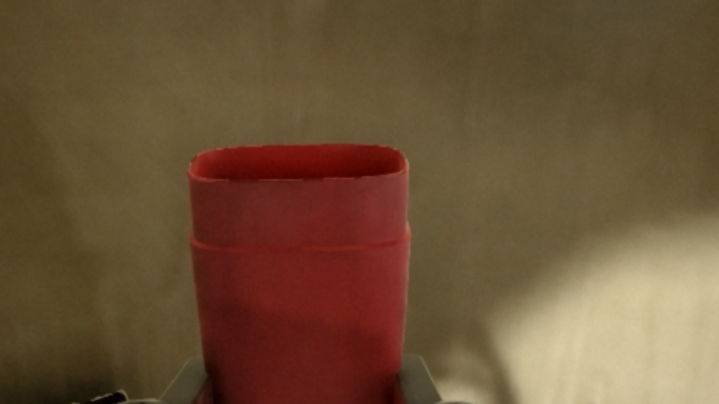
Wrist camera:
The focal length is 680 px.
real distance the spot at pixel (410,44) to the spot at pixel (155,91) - 79 mm
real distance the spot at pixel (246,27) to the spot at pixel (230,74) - 15 mm
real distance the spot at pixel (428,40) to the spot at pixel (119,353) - 147 mm
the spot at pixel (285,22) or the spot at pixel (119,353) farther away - the spot at pixel (119,353)
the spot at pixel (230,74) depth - 203 mm
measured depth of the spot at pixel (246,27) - 199 mm
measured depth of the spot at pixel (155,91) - 204 mm
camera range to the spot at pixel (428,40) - 202 mm
